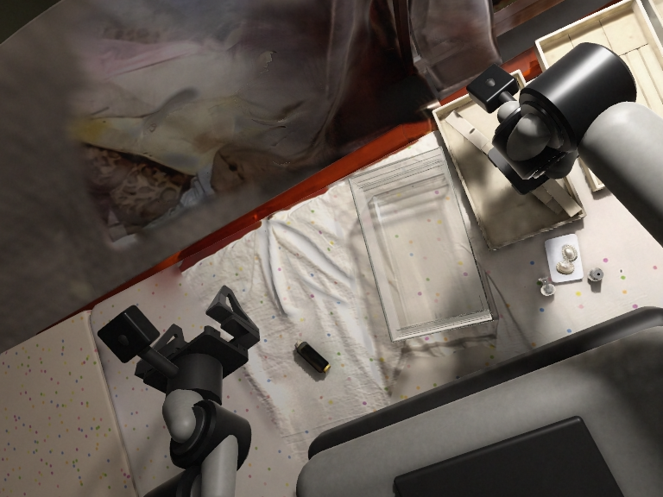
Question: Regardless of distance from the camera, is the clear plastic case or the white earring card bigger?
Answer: The clear plastic case

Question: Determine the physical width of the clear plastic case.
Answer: Approximately 5.4 in

